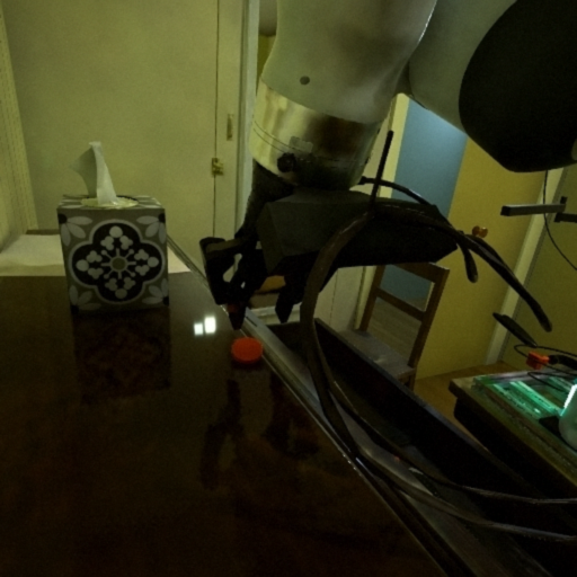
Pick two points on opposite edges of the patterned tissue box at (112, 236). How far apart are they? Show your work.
Real size: about 17.5 cm
Edges: (106, 167), (120, 310)
Apparent size = sqrt((120 - 106)^2 + (310 - 167)^2) = 144 px
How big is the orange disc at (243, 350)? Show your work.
Real size: about 3.1 cm
Edges: (232, 350), (262, 350)
Apparent size = 262 - 232 = 30 px
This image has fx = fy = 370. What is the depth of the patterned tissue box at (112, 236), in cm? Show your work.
Depth = focal length * real size / apparent size = 370 * 17.5 / 144 = 45.0 cm
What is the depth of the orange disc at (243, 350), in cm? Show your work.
Depth = focal length * real size / apparent size = 370 * 3.1 / 30 = 38.2 cm
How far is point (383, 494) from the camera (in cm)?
25.2
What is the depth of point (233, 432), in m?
0.288
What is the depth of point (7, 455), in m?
0.250
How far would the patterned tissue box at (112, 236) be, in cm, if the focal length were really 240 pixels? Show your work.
Depth = focal length * real size / apparent size = 240 * 17.5 / 144 = 29.2 cm
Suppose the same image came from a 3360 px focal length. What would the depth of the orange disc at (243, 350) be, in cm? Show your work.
Depth = focal length * real size / apparent size = 3360 * 3.1 / 30 = 347.2 cm
